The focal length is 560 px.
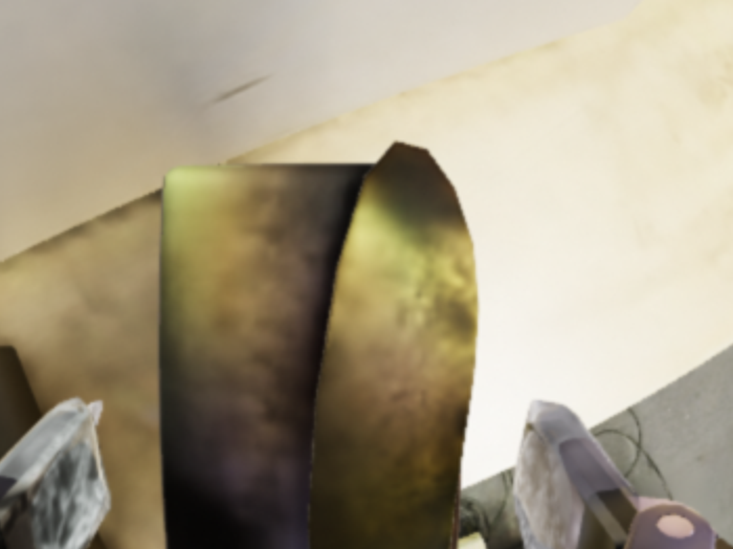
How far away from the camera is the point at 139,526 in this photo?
0.22m

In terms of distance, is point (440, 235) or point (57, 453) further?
point (440, 235)

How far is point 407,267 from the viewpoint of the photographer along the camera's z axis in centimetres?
10.4

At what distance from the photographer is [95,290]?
229 mm

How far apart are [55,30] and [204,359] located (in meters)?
0.07

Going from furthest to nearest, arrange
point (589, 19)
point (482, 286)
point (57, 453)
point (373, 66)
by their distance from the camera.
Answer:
point (482, 286), point (589, 19), point (373, 66), point (57, 453)

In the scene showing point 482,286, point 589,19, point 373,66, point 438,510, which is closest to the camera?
point 438,510

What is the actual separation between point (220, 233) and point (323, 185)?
0.02 meters

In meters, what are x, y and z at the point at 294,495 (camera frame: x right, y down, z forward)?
(-0.014, 0.045, 0.108)

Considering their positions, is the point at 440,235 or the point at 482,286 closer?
the point at 440,235

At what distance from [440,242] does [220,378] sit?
0.05 m

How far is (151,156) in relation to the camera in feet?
0.52

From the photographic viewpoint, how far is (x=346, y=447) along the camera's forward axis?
10.1 cm

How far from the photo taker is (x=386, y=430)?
0.333ft

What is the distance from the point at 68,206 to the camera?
163mm

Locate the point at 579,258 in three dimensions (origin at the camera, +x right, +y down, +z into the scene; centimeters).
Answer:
(9.9, -0.6, 24.9)

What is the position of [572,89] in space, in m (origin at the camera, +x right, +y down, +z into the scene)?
(0.104, -0.091, 0.256)

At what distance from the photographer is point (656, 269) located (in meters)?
0.25

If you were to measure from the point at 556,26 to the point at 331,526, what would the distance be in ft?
0.61

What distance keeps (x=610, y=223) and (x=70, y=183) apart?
0.23m

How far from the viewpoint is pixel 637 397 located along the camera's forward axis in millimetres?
247

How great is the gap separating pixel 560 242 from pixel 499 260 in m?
0.03

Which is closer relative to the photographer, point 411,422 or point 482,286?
point 411,422
